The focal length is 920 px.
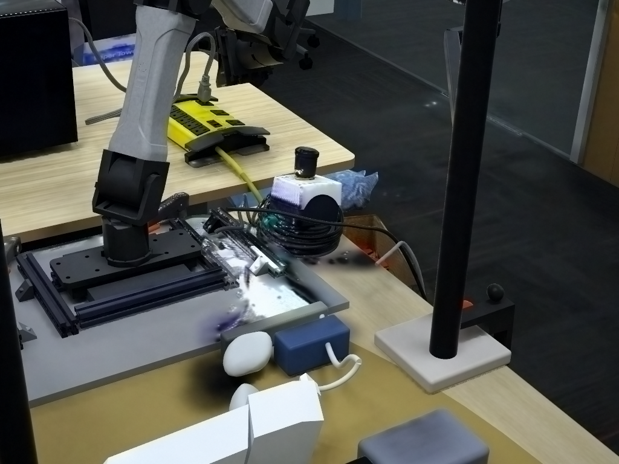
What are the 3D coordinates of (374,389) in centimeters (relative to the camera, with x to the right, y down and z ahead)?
(7.8, 19.0, 110.8)

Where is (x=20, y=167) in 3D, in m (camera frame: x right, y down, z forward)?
(-0.499, -0.111, 1.585)

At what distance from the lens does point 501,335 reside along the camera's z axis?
1.212 metres

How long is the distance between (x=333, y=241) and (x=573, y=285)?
1763 millimetres

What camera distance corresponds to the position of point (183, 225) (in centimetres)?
138.6

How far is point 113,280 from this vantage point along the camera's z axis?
1.239 metres

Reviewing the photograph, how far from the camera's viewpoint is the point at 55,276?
48.41 inches

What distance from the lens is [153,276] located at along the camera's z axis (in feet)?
4.121

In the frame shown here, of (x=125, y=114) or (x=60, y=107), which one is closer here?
(x=125, y=114)

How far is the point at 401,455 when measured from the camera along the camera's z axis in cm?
92.9

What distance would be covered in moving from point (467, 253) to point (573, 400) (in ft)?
4.980

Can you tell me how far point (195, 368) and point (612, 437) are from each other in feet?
4.987

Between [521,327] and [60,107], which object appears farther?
[521,327]

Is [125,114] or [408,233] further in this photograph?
[408,233]

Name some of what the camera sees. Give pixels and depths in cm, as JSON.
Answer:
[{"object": "yellow power cord", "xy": [248, 180], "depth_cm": 156.8}, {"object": "blue box", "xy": [306, 348], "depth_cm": 111.3}, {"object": "grey cable", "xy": [187, 64], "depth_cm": 168.5}]

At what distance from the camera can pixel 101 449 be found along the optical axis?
1.002 meters

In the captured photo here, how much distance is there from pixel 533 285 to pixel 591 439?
1931mm

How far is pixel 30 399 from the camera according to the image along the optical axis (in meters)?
1.052
